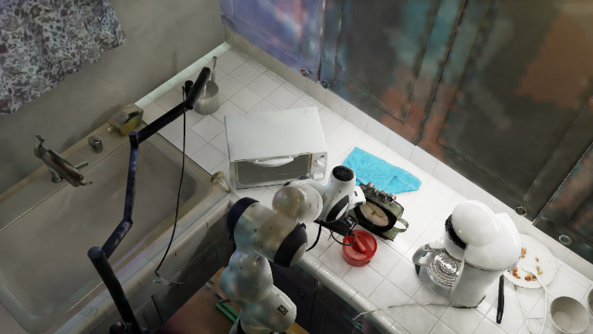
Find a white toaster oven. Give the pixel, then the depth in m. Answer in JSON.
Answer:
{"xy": [282, 141], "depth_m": 2.007}

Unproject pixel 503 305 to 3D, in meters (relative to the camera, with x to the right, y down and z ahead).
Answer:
(0.699, 0.468, 1.857)

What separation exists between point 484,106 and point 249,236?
2.198 ft

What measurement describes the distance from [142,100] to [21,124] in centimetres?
53.6

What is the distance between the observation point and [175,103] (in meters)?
2.362

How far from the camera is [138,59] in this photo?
7.304 feet

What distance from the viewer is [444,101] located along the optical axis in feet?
4.803

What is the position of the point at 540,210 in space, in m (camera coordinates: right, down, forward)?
(0.655, 0.117, 1.476)

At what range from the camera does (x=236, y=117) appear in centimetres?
206.9

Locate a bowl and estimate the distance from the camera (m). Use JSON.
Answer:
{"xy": [572, 311], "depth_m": 1.853}

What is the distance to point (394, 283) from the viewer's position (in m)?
1.910

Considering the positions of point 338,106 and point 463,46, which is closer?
point 463,46

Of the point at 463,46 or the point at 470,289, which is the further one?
the point at 470,289

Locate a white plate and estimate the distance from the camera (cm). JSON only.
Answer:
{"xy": [543, 253], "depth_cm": 197.4}

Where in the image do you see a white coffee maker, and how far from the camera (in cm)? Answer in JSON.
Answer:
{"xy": [494, 244], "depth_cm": 163.8}

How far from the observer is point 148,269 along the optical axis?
189.9 cm

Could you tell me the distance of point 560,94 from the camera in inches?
47.73

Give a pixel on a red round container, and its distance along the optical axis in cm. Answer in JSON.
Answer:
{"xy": [357, 256], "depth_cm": 190.1}

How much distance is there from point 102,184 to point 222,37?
876mm

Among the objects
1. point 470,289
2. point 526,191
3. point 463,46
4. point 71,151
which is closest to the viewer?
point 463,46

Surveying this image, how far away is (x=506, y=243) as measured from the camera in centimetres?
164.7

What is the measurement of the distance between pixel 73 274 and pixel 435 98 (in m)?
1.488
